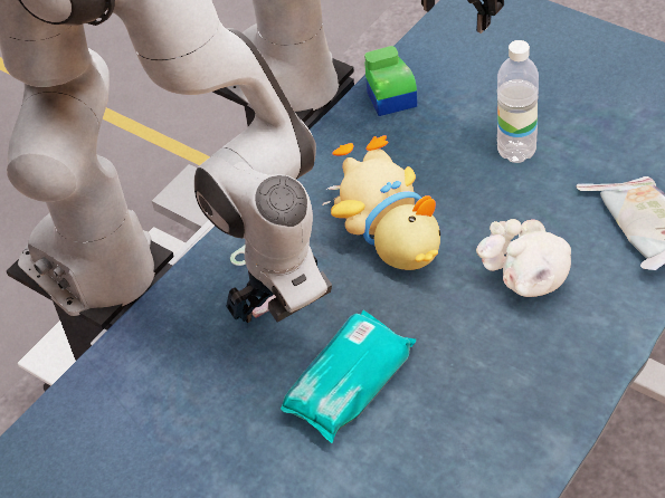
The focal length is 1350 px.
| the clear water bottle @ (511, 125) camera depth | 214 centimetres |
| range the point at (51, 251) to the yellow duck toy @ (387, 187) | 52 centimetres |
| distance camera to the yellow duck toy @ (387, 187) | 205 centimetres |
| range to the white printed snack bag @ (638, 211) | 207 centimetres |
